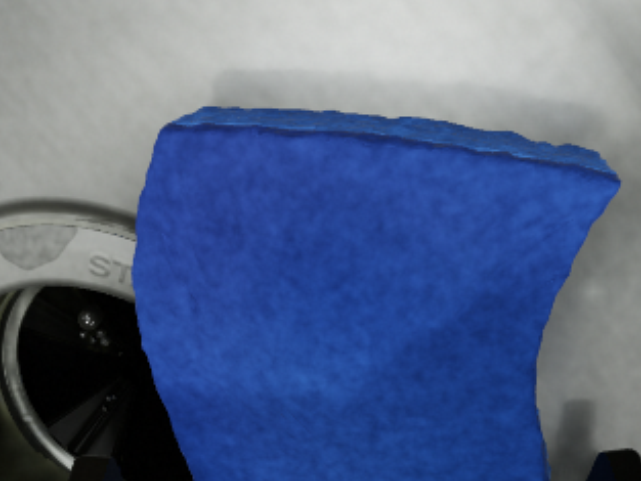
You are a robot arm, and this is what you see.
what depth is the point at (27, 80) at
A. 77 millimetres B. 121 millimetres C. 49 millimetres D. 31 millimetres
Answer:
B
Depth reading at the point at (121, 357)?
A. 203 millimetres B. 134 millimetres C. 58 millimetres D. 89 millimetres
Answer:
A
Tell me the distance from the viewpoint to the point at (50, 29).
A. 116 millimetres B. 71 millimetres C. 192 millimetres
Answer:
A
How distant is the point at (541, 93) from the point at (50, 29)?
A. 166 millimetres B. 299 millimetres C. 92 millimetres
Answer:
C
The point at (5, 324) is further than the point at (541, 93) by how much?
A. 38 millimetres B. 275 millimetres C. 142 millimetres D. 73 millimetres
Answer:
D
